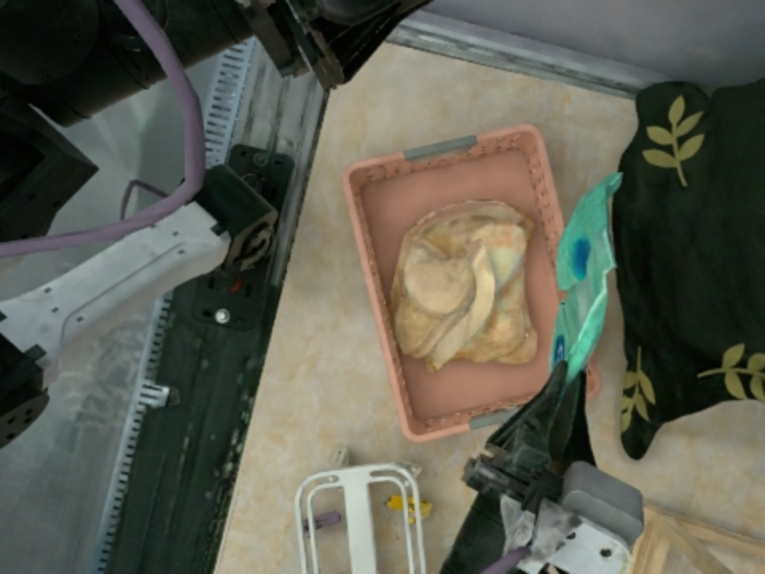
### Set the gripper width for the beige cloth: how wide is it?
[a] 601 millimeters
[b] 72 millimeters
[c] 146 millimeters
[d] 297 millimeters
[c] 146 millimeters

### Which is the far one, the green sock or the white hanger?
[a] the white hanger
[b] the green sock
[a] the white hanger

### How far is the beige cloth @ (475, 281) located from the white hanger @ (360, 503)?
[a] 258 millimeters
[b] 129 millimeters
[a] 258 millimeters

